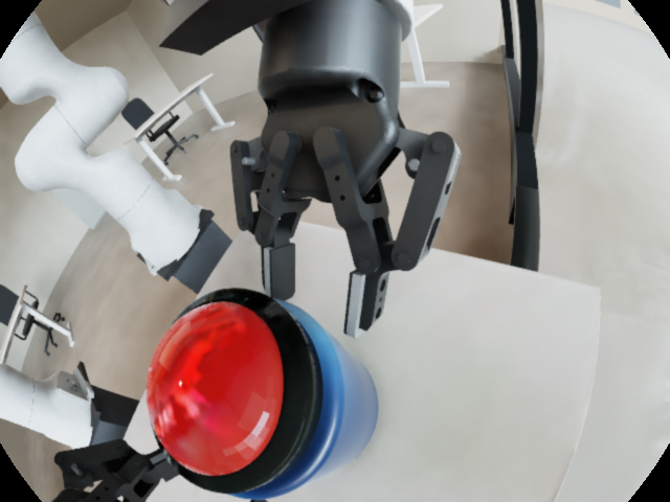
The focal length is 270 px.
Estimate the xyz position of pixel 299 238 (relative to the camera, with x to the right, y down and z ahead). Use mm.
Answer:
(-37, -13, 275)

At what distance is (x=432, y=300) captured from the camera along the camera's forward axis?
0.626ft

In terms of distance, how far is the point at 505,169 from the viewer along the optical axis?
45.38 inches

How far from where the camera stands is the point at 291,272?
0.568ft

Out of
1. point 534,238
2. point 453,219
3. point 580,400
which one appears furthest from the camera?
point 453,219

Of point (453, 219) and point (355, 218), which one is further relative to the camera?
point (453, 219)

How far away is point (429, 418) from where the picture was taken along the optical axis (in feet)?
0.469

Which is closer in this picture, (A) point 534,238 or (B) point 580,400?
(B) point 580,400

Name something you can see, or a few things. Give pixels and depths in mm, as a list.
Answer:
- button (224, 358): 83 mm

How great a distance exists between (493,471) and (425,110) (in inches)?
81.23

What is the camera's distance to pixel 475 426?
0.422ft

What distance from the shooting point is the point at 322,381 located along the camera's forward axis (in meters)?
0.100

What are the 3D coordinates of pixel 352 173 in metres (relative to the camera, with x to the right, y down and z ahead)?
(0.007, -0.034, 0.112)

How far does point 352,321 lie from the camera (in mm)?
132

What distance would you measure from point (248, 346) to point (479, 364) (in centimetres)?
15.1

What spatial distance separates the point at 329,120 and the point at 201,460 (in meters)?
0.152

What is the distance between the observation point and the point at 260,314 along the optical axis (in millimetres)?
106

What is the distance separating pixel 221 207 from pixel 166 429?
6.364 feet
